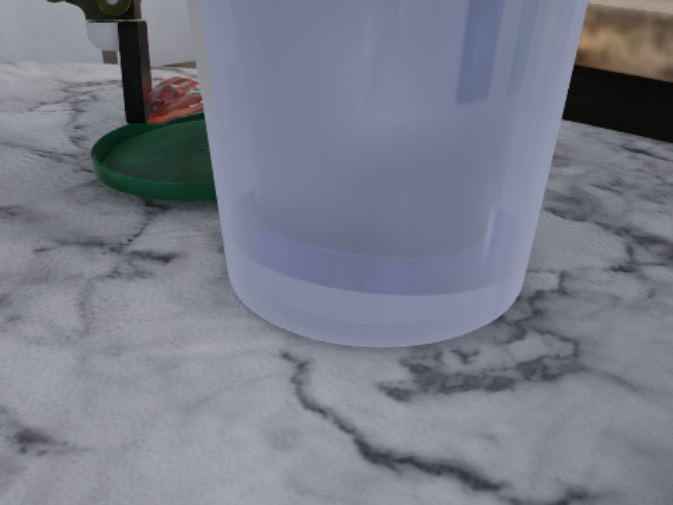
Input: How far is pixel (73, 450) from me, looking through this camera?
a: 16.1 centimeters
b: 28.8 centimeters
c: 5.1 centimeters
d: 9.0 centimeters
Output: a
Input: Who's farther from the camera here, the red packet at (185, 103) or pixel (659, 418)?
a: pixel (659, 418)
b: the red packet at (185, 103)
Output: b
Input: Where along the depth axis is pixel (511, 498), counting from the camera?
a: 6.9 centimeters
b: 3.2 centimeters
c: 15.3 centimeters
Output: c
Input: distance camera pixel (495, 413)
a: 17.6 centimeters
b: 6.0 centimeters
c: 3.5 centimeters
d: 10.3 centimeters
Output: a
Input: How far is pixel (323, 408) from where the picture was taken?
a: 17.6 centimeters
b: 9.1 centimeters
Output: a
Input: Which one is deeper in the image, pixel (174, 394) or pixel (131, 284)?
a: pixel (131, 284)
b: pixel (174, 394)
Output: a
